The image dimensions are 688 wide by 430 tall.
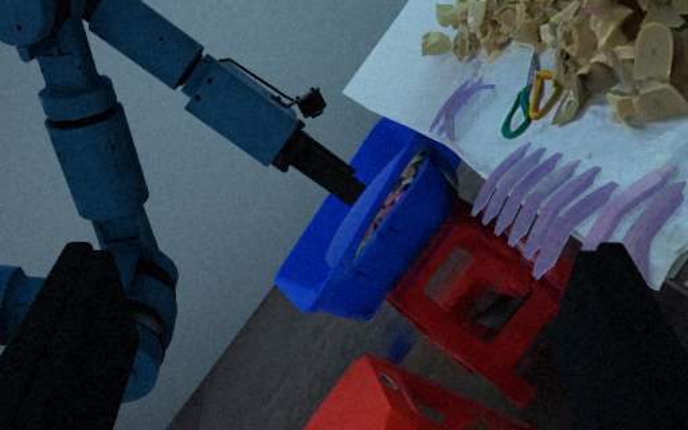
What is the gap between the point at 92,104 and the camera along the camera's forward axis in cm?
54.2

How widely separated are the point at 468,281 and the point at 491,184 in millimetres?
1080

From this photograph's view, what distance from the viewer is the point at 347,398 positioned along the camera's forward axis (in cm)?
131.7

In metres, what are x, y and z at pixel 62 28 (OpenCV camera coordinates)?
(-0.229, -0.152, 0.520)

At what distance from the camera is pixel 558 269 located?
1.522 m

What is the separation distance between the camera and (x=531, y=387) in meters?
1.576

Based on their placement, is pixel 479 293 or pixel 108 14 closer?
pixel 108 14

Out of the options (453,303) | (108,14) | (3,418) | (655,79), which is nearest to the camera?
(3,418)

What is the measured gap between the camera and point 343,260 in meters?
1.375

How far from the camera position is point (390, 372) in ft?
4.350

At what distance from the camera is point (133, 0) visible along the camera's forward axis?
1.798 feet

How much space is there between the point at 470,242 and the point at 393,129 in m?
0.394

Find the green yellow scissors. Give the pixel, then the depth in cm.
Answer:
(526, 106), 85.7 cm

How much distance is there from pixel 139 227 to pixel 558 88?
53.5cm

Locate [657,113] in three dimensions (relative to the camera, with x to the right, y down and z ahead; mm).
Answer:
(295, -95, 600)

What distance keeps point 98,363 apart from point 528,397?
1624 millimetres

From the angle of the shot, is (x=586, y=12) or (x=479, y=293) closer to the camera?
(x=586, y=12)

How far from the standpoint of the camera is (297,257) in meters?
1.807
